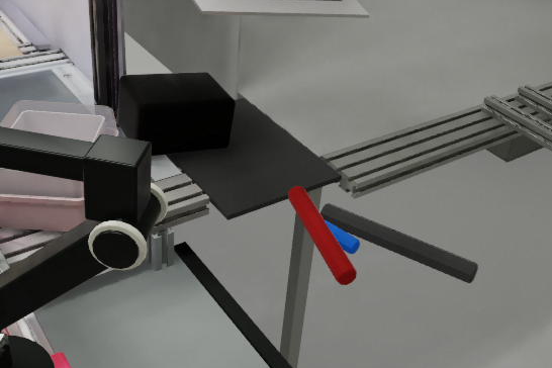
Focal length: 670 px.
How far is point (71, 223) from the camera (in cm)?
83.0
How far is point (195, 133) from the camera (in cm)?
101.7
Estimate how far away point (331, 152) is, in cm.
109.8
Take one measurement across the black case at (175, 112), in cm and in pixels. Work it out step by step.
Real size ~ 18.5 cm
Edge pixels: (117, 115), (234, 111)
Size in pixels = sqrt((234 - 117)**2 + (115 - 111)**2) = 117 px
